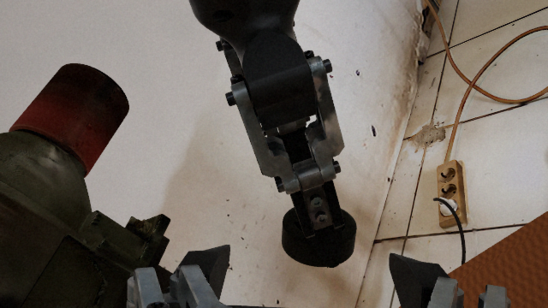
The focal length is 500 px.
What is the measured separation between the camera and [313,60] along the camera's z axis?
0.621 ft

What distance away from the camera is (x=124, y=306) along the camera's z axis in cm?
41.4

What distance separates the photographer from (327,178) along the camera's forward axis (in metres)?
0.211

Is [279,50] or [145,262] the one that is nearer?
[279,50]

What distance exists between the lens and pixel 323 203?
0.230m

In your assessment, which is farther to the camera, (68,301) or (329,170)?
(68,301)

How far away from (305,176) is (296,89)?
0.134ft

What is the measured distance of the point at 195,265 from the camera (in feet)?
0.500

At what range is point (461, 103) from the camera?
1217mm

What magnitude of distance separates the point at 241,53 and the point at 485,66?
46.41 inches

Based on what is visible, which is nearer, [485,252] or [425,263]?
[425,263]

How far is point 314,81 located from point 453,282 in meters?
0.088

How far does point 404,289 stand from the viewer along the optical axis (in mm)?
191

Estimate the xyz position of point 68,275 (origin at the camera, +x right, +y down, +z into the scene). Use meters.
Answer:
(-0.159, 0.094, 0.384)

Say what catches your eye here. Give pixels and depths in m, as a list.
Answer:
- orange-brown cable [518, 102]: 1.089 m
- black power cord [442, 200]: 0.994 m
- tan power strip [455, 185]: 1.080 m
- dark red cylinder [83, 91]: 0.471 m

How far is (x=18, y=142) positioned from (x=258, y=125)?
300 mm

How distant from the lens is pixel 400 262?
0.201 metres

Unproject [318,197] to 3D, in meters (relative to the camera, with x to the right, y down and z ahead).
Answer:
(0.020, 0.019, 0.225)
